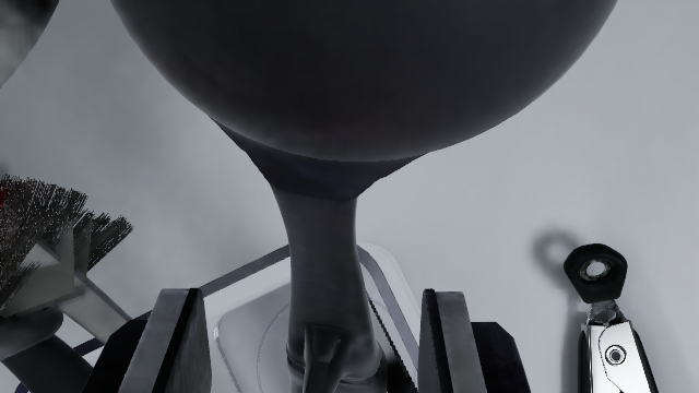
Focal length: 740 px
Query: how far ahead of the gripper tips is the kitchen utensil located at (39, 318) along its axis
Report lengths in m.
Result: 0.035 m
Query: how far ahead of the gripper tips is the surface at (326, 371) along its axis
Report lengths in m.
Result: 0.062 m
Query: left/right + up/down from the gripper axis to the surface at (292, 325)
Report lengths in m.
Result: left by 0.010 m, down by 0.049 m
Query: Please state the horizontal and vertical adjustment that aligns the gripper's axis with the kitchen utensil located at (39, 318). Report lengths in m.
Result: left by 0.064 m, down by 0.020 m
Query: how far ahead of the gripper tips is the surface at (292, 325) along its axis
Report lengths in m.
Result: 0.074 m
